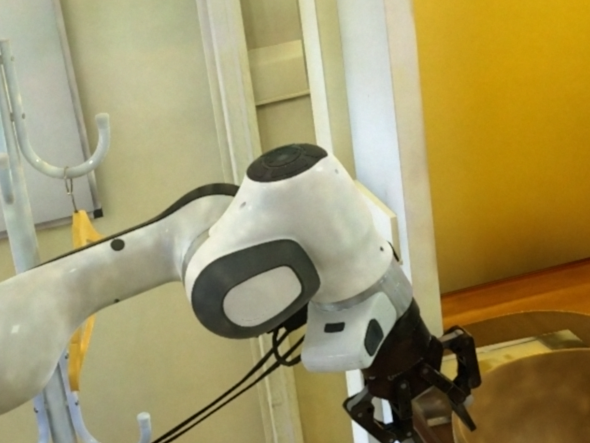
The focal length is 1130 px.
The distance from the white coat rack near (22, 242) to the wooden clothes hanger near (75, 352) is 21cm.
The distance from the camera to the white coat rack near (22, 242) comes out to 157cm.
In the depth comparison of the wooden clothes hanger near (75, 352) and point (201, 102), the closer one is the wooden clothes hanger near (75, 352).
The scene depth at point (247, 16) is 256cm.
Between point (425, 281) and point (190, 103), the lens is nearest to point (425, 281).
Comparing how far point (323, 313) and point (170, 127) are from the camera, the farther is point (170, 127).
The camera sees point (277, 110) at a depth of 266cm.
